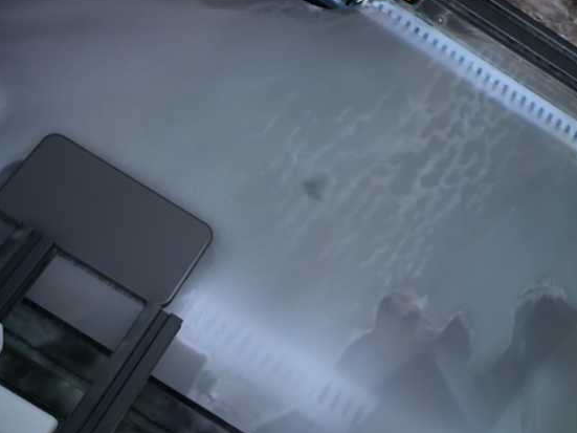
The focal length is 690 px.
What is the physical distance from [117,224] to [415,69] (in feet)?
1.08

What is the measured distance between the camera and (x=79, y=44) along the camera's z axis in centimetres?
61.7

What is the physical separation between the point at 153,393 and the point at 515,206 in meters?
0.37

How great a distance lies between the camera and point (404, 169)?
643 millimetres

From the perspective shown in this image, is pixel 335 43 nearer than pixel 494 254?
No

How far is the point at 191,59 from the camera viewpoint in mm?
636

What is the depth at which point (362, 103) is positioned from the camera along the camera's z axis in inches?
25.94

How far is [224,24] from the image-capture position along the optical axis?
0.66 metres

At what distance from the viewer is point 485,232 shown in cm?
63.8

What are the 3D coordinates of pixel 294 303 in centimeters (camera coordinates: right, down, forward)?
(0.5, 7.2, 57.5)

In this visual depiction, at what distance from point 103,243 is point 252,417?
179mm

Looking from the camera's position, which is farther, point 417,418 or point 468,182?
point 468,182

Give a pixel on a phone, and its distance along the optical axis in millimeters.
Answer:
[120,237], 554 millimeters

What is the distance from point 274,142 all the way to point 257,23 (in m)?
0.13

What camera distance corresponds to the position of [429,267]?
613mm

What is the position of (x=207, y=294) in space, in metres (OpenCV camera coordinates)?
(-0.065, 0.063, 0.563)

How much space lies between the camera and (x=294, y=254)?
59.0 centimetres

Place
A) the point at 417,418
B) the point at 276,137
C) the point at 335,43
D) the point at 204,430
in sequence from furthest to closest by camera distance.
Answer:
the point at 335,43 > the point at 276,137 > the point at 417,418 > the point at 204,430
